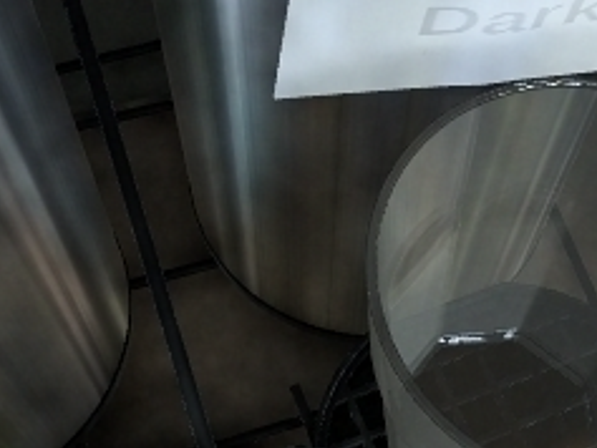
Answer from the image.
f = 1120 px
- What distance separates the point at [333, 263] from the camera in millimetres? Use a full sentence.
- In camera coordinates, the point at [333, 263] has a depth of 372 millimeters.
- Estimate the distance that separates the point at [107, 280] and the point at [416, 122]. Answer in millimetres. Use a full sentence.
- The vector from the point at [107, 280] to the point at [416, 122] has a length of 145 millimeters.
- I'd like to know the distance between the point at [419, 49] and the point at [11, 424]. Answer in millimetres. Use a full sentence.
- The actual distance between the point at [419, 49] and the point at [11, 424] is close to 192 millimeters.
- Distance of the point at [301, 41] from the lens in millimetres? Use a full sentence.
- Along the camera's viewing axis, the point at [301, 41] is 239 millimeters out.
